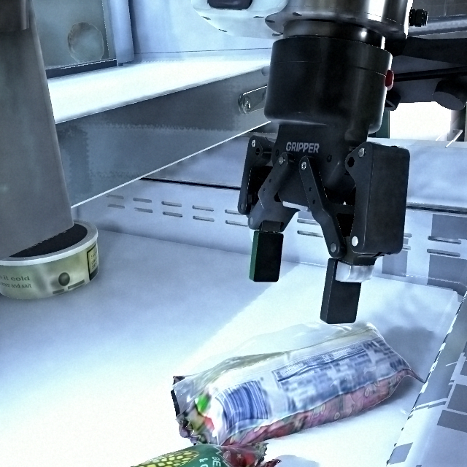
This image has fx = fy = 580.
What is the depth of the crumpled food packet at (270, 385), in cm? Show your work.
True span ≈ 15.3 cm
Edge pixels: (175, 413), (393, 349)
Span in the image = sqrt((393 - 175)^2 + (413 - 349)^2) = 227 px
Distance = focal length * true span / span in the image = 580 * 15.3 / 227 = 39.1 cm
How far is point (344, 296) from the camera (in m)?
0.337
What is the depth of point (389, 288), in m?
0.551
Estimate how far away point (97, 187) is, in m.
0.419
